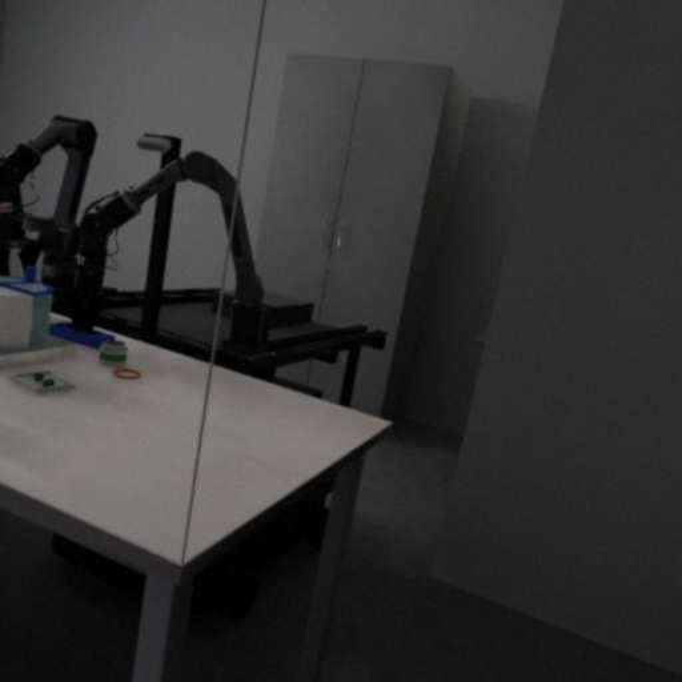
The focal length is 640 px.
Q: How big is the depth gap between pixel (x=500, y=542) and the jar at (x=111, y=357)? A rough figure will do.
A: Pixel (x=500, y=542) is 79 cm farther back.
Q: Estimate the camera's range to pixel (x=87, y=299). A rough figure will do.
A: 142 cm.
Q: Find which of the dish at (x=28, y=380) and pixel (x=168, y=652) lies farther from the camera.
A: My answer is the dish at (x=28, y=380).
